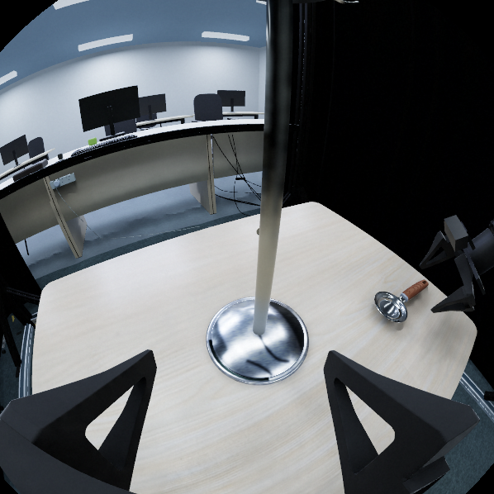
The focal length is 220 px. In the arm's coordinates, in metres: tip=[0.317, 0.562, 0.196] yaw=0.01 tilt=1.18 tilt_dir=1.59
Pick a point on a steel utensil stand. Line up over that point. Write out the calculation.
Steel utensil stand: pixel (272, 338)
Spot straight below the gripper: (239, 418)
Offset right in the picture ~ 0.041 m
Offset up in the picture ~ 0.105 m
Picture right, in the arm's axes = (cos(yaw), sin(yaw)) = (cos(0.01), sin(0.01)) = (1.000, 0.010)
Picture up, in the arm's axes = (-sin(yaw), cos(yaw)) = (-0.010, 1.000)
Move = offset right * picture right + offset up * picture up = 0.041 * (1.000, 0.010) + 0.105 * (-0.010, 1.000) = (0.040, 0.105) m
Goal = tip + move = (0.317, 0.562) + (0.040, 0.105) = (0.357, 0.667) m
Length of the move = sqrt(0.040**2 + 0.105**2) = 0.112 m
Already lined up (within 0.02 m)? 0.112 >= 0.02, so no
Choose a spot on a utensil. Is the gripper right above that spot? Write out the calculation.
Utensil: pixel (393, 307)
Spot straight below the gripper: (239, 418)
Offset right in the picture ~ 0.274 m
Offset up in the picture ~ 0.157 m
Picture right, in the arm's axes = (cos(yaw), sin(yaw)) = (cos(0.01), sin(0.01)) = (1.000, 0.010)
Picture up, in the arm's axes = (-sin(yaw), cos(yaw)) = (-0.010, 1.000)
Move = offset right * picture right + offset up * picture up = 0.274 * (1.000, 0.010) + 0.157 * (-0.010, 1.000) = (0.272, 0.160) m
Goal = tip + move = (0.317, 0.562) + (0.272, 0.160) = (0.589, 0.722) m
Length of the move = sqrt(0.272**2 + 0.160**2) = 0.316 m
Lined up (within 0.02 m)? 0.316 >= 0.02, so no
